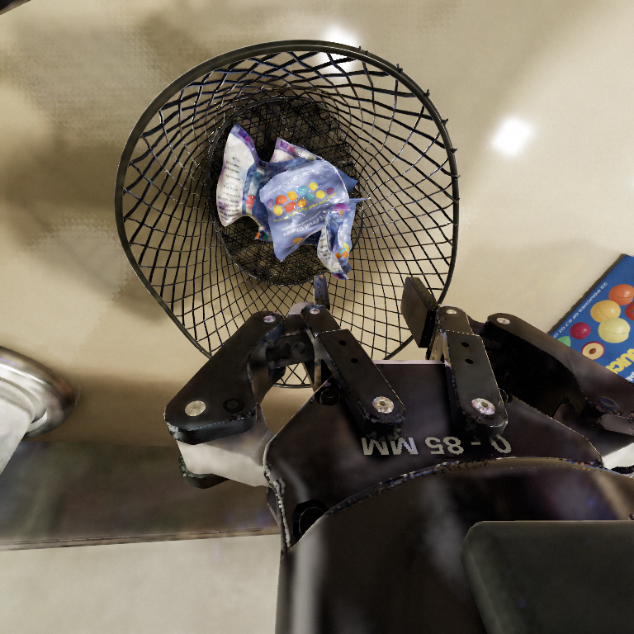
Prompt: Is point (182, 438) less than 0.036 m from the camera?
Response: no

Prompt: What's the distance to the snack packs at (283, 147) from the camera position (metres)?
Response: 0.215

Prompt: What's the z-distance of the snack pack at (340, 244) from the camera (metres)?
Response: 0.211

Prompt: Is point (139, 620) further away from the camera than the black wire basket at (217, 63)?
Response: yes

